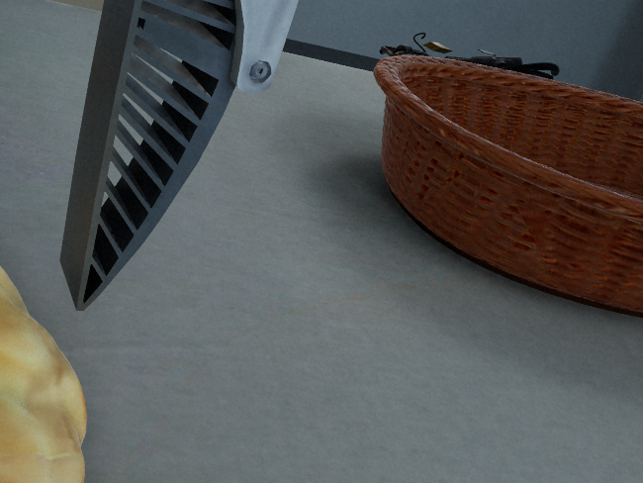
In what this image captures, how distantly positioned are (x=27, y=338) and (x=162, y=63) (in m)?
0.079

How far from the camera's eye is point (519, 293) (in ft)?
1.276

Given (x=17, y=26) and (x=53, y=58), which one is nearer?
(x=53, y=58)

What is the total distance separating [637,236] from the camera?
1.183 ft

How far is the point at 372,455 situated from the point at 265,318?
0.237 feet

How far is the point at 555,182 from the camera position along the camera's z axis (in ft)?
1.135

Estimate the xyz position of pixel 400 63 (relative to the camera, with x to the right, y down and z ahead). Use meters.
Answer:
(0.047, -0.110, 0.472)

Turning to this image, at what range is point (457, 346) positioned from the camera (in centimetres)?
32.4

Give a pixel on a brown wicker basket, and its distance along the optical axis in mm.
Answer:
(464, 132), 366 mm

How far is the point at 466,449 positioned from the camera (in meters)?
0.266

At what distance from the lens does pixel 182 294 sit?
293mm

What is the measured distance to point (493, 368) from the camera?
31.8 centimetres

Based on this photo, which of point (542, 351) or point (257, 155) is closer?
point (542, 351)

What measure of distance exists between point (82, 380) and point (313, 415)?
7.5cm

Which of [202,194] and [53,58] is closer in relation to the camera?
[202,194]

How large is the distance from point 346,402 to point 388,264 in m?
0.116

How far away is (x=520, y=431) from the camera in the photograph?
28.6 centimetres

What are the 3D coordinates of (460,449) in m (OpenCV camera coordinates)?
(0.045, 0.068, 0.265)
